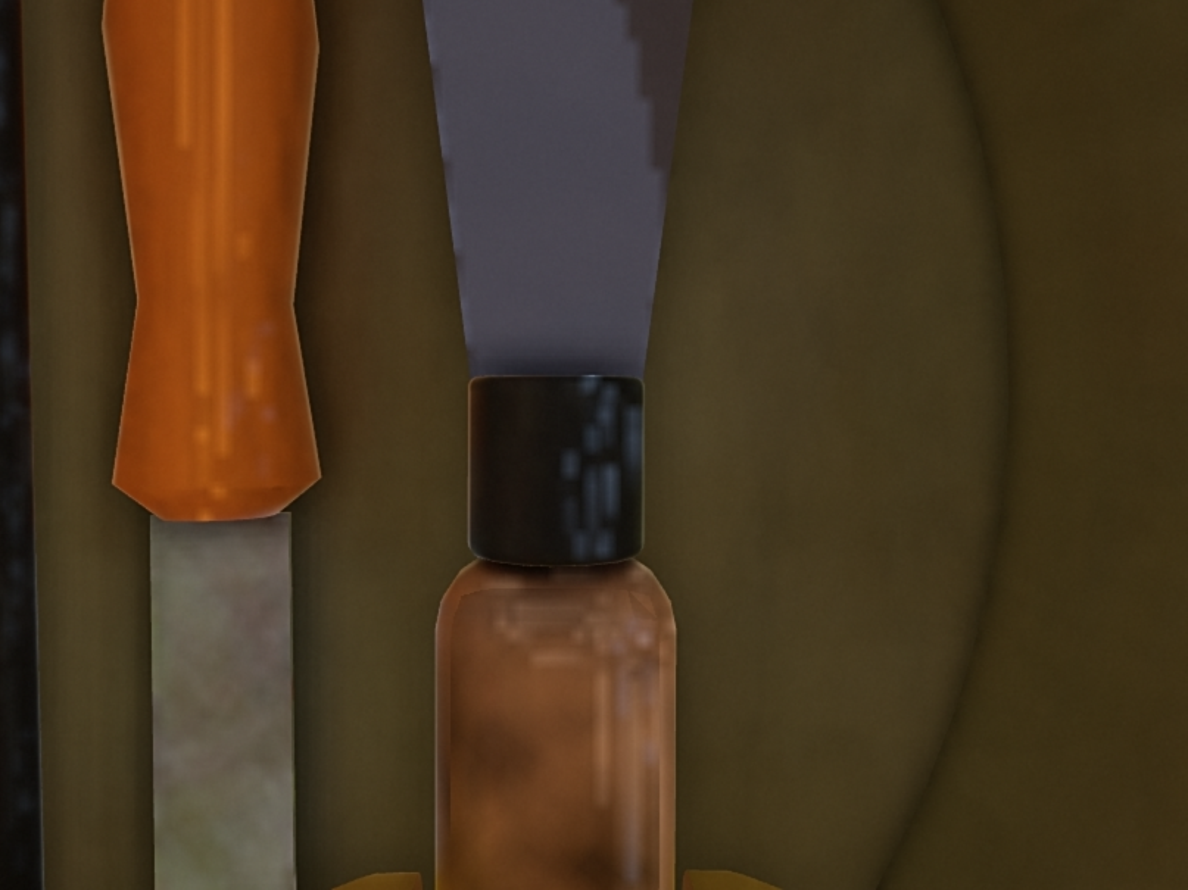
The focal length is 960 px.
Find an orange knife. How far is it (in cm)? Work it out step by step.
Pixel: (234, 59)
Opposite edges: (120, 419), (311, 418)
Size in pixels = √((311 − 120)² + (419 − 418)²) = 191 px
True size ≈ 2.0 cm
Depth = focal length × true size ÷ size in pixels = 960 × 2.0 ÷ 191 = 10.1 cm
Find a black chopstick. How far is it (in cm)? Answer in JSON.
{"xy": [0, 239], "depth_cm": 9.6}
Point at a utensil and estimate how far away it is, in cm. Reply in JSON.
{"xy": [552, 114], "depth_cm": 8.3}
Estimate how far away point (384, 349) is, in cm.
11.7
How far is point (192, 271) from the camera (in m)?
0.100
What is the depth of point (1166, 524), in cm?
9.8
